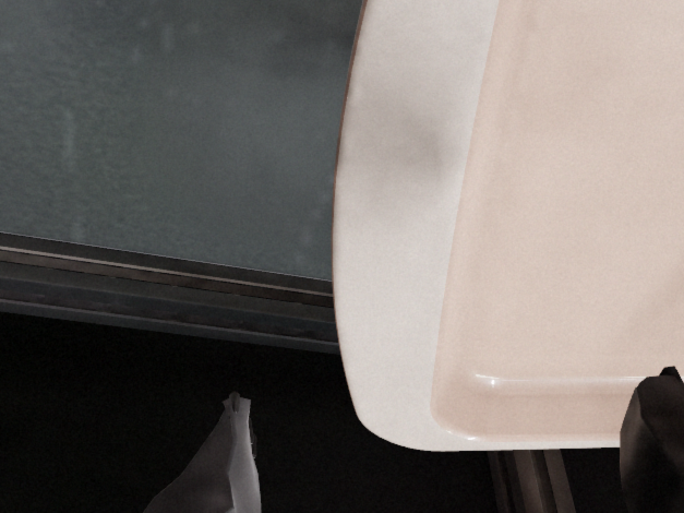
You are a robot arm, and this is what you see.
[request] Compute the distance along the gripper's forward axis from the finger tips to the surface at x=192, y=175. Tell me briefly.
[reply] I'd say 18.1 centimetres.
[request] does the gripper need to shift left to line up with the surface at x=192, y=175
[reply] Yes.
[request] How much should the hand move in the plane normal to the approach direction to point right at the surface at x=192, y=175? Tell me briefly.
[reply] Shift 6.7 centimetres to the left and 5.4 centimetres down.
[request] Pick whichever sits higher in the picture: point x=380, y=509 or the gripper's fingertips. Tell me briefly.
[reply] The gripper's fingertips are higher in the picture.
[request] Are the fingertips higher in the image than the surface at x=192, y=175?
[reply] No.
